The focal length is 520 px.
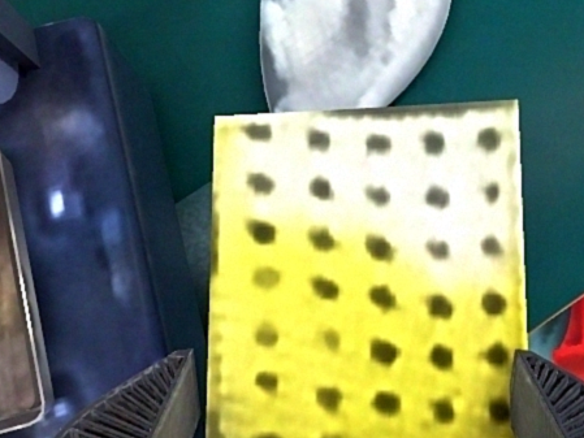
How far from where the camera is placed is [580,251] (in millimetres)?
257

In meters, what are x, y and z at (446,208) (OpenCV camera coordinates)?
(0.050, -0.003, 0.164)

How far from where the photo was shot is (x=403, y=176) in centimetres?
16.4

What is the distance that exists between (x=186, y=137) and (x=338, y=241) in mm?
151

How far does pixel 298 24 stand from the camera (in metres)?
0.26

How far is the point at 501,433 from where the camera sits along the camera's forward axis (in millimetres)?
156

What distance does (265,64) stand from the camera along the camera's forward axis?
266mm

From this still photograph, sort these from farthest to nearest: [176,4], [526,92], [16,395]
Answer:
[176,4] > [526,92] > [16,395]

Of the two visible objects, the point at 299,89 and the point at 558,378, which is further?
the point at 299,89

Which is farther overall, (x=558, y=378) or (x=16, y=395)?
(x=16, y=395)

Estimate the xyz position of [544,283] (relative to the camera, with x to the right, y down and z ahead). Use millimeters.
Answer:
(131, 33, 256)

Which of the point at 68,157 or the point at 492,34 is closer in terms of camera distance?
the point at 68,157

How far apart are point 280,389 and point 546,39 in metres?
0.24

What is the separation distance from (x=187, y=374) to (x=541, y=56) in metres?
0.25

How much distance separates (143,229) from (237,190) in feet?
0.20

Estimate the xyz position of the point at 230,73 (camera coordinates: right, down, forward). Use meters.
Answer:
(-0.032, -0.078, 0.290)

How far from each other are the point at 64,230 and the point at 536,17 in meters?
0.26

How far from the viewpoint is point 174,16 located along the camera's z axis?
299mm

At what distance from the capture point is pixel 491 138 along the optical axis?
168 mm

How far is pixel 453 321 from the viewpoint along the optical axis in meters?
0.16

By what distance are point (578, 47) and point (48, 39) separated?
0.26 metres

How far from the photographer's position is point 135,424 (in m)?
0.14

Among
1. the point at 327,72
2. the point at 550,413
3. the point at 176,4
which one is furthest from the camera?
the point at 176,4
